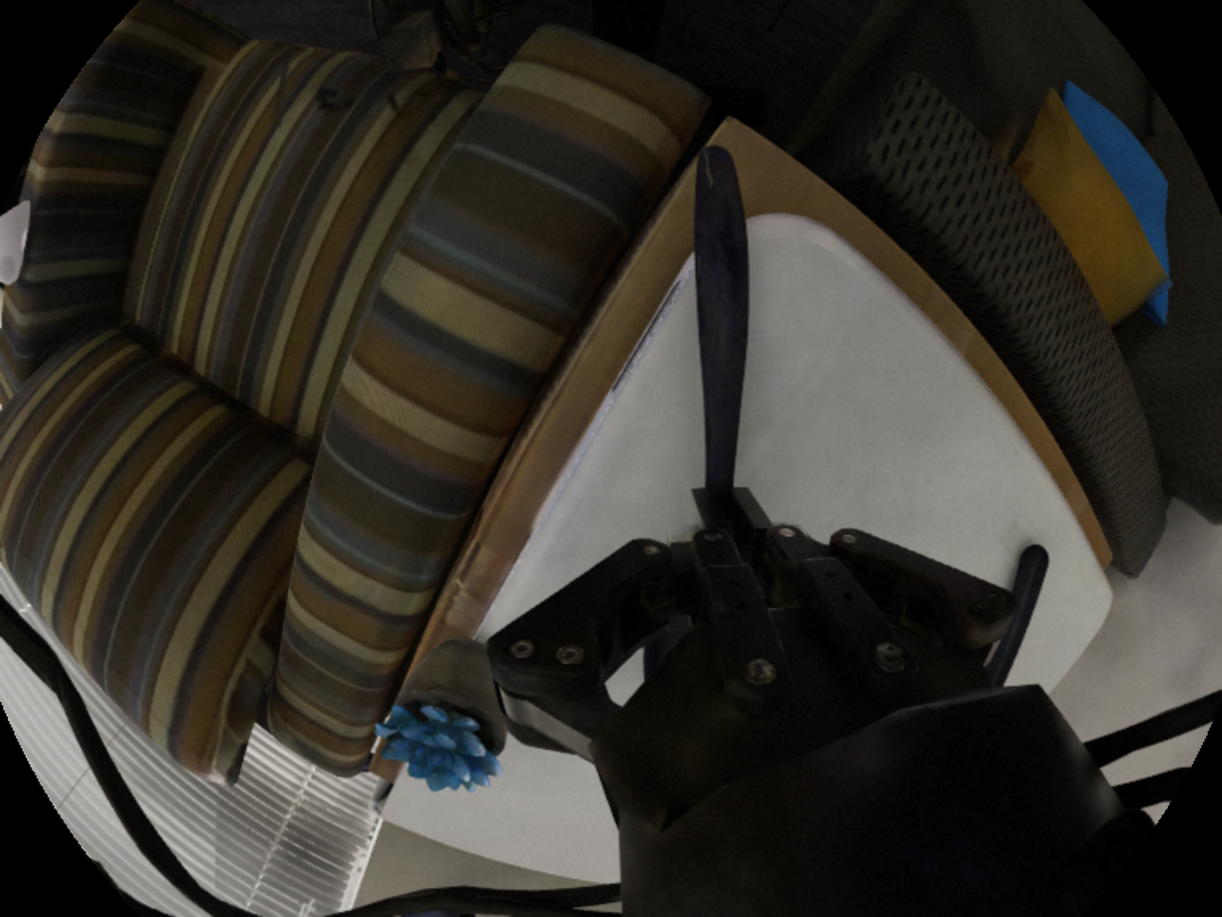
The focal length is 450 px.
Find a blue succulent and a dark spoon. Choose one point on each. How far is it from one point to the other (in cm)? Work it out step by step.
Blue succulent: pixel (457, 721), depth ≈ 17.3 cm
Dark spoon: pixel (721, 401), depth ≈ 15.1 cm
Difference in the image plane ≈ 17.5 cm
Depth difference = 17.3 - 15.1 = 2.2 cm
Total distance = sqrt(difference in the image plane^2 + depth difference^2) = sqrt(17.5^2 + 2.2^2) = 17.6 cm
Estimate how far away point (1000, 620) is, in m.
0.074
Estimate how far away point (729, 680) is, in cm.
6.8
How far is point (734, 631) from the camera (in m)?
0.079
